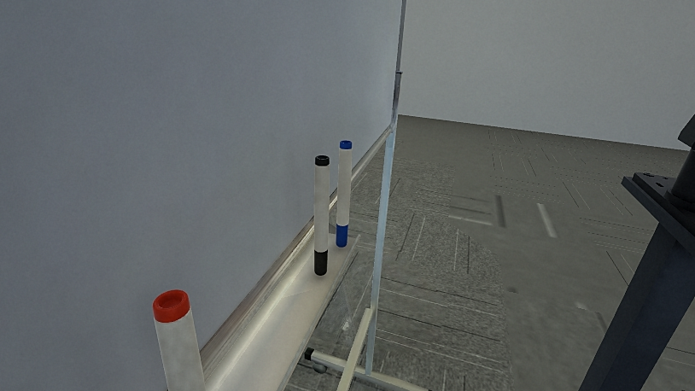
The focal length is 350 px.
Looking at this photo, what's the depth of the white marker at <174, 317>?
a. 4.3 in
b. 35.3 in
c. 17.5 in
d. 8.7 in
a.

What's farther from the viewpoint: the point at <179, 288> or the point at <381, 61>?
a. the point at <179, 288>
b. the point at <381, 61>
b.

the depth at the point at <159, 51>?
a. 13.8 in
b. 5.1 in
c. 8.4 in
b.

What depth would a depth sensor at the camera report for the point at <300, 109>?
a. 16.0 in
b. 25.3 in
c. 10.2 in
c.

What's the camera's distance to the point at <133, 333>?
a. 3.9 in
b. 5.6 in
b.

What is the true 3D distance from the point at <265, 292> to the white marker at <174, 317>?
a. 5.3 in
b. 10.6 in
a.

Tell me by how much the point at <265, 292> is farther from the camera than the point at <32, 294>.
a. 22.0 in
b. 2.7 in
c. 5.4 in
d. 10.9 in
c.

